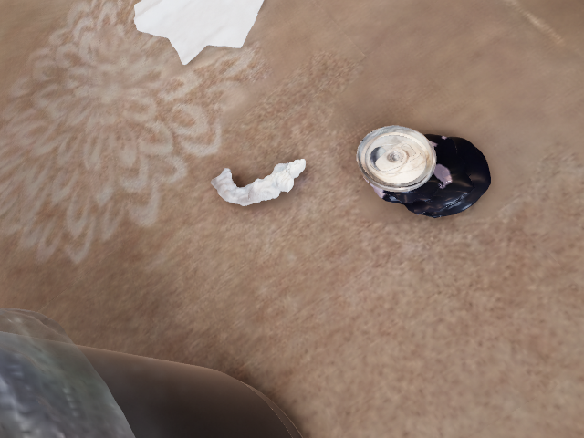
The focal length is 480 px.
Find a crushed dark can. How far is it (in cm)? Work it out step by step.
Pixel: (413, 169)
Edges: (356, 160), (489, 185)
Apparent size = sqrt((489 - 356)^2 + (185 - 160)^2) = 135 px
Real size: about 9.5 cm
Distance from the camera = focal length * real size / apparent size = 480 * 9.5 / 135 = 33.8 cm
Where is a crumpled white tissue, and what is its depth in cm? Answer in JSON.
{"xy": [255, 194], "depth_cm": 41.1}
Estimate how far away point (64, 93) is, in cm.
65.1
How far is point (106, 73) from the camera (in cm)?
62.2
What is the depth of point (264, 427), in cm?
28.2
